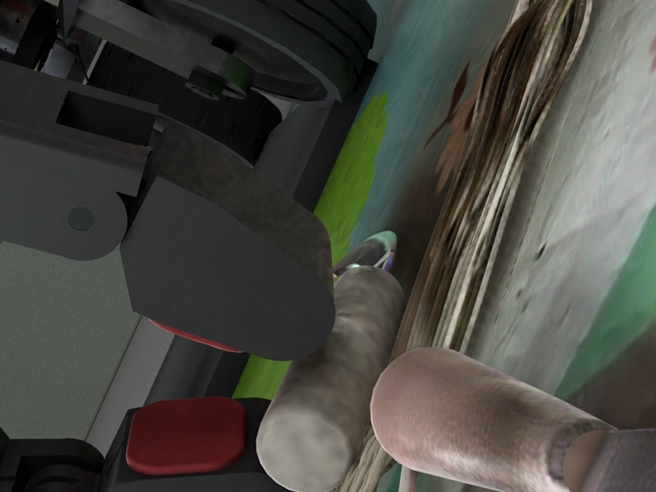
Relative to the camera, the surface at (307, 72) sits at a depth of 0.796 m.
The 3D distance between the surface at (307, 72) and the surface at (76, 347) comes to 1.303 m.
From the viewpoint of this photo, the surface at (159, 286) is 0.369 m away.
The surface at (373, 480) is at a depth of 0.360 m.
